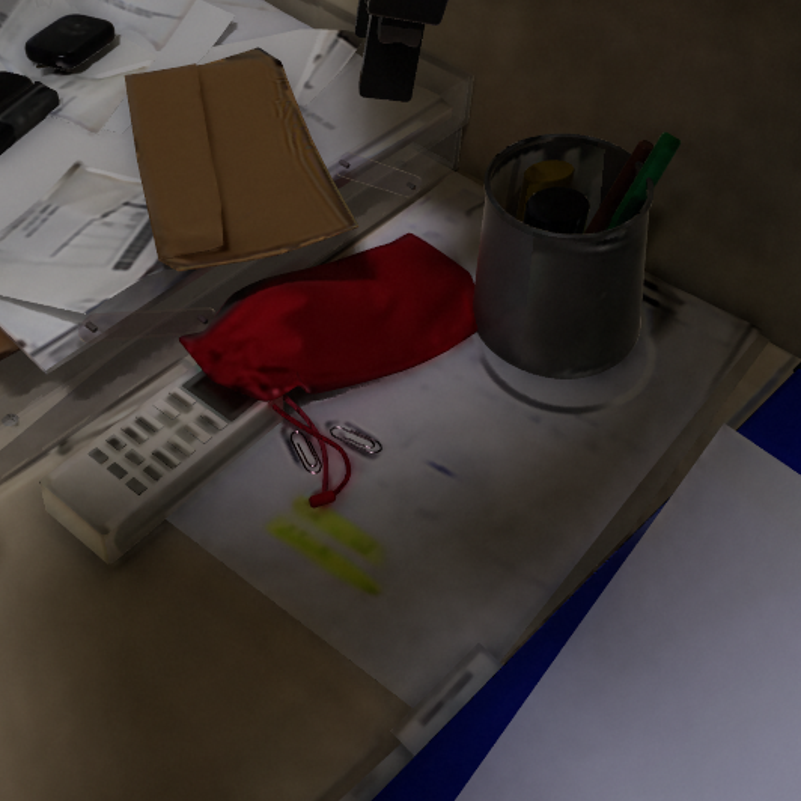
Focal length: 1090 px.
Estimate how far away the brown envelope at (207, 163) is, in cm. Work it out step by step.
True span ~ 9.5 cm
Opposite edges: (140, 178), (313, 141)
Span in pixels = sqrt((313 - 140)**2 + (178 - 141)**2) = 177 px
Depth = focal length * true span / span in pixels = 1090 * 9.5 / 177 = 58.5 cm
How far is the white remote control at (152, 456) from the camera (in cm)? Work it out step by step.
True span ~ 9.6 cm
Opposite edges: (67, 528), (233, 389)
Span in pixels = sqrt((233 - 67)**2 + (528 - 389)**2) = 217 px
Depth = focal length * true span / span in pixels = 1090 * 9.6 / 217 = 48.2 cm
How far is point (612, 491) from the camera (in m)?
0.514
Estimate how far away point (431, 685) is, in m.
0.435
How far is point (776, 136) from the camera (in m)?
0.550
